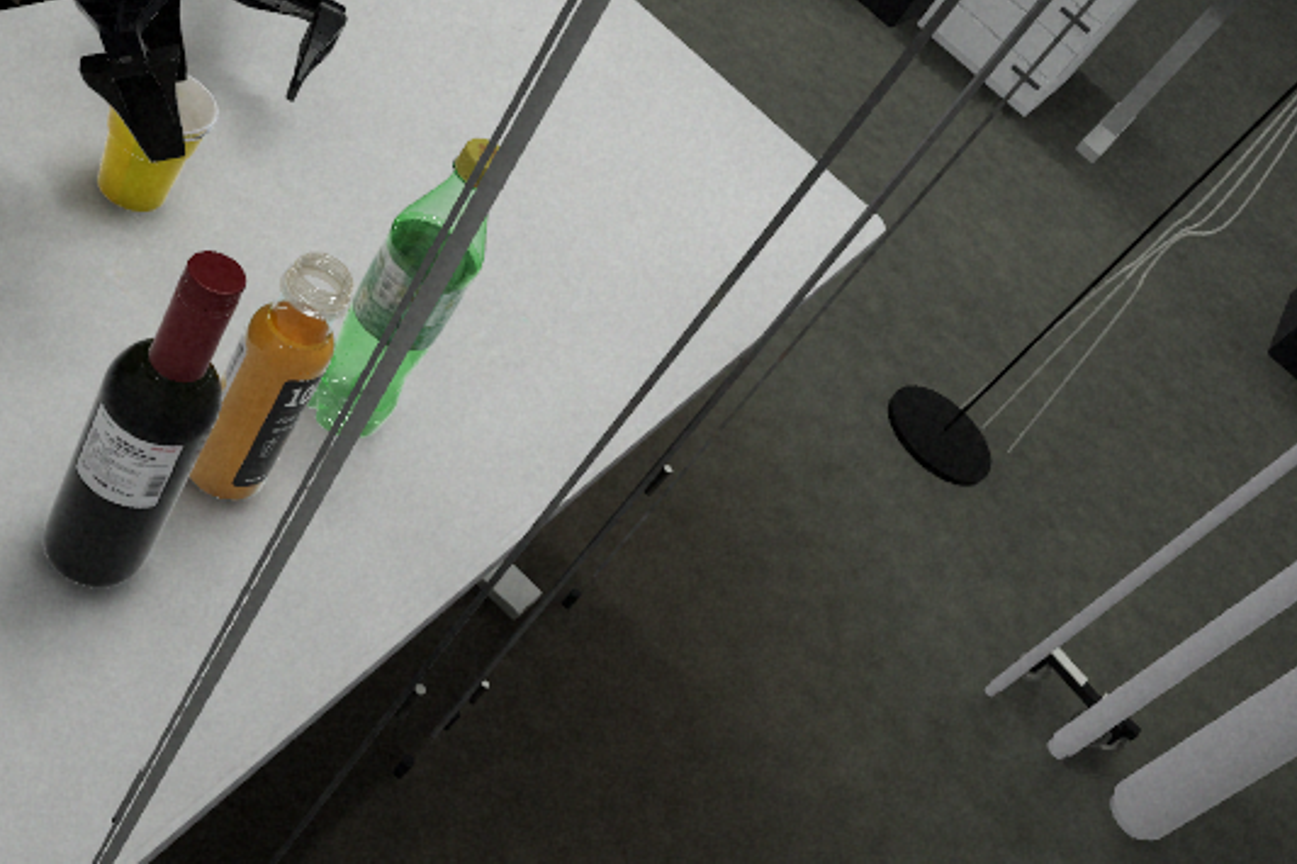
the dark wine bottle located at (152, 453) grasp width (mm) = 60
farther item, the orange juice bottle located at (259, 414) vs the dark wine bottle located at (152, 453) = orange juice bottle
spatial distance the dark wine bottle located at (152, 453) to the orange juice bottle located at (259, 414) (mm) = 118
